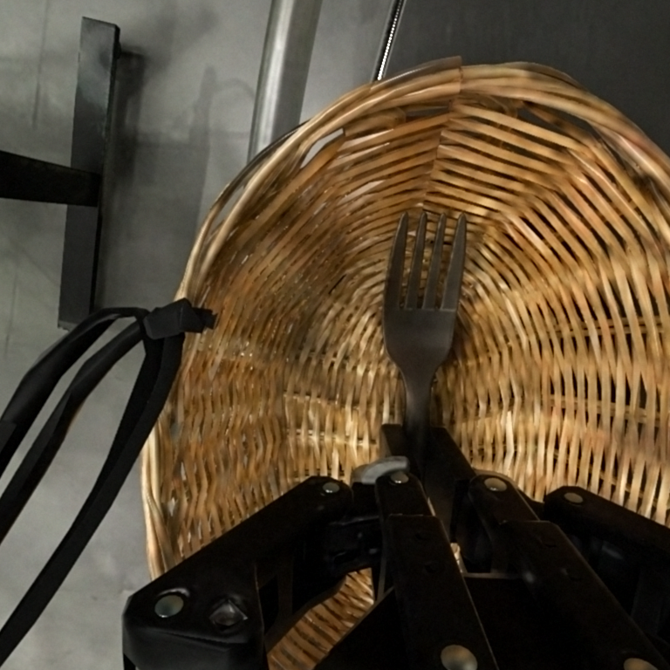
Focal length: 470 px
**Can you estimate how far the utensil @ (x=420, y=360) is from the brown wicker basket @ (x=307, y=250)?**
5.5cm.

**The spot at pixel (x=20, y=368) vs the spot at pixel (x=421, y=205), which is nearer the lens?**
The spot at pixel (x=421, y=205).

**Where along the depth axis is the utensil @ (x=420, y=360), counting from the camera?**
16.1cm.

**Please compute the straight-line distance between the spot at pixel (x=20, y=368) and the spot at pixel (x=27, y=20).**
70.8cm.

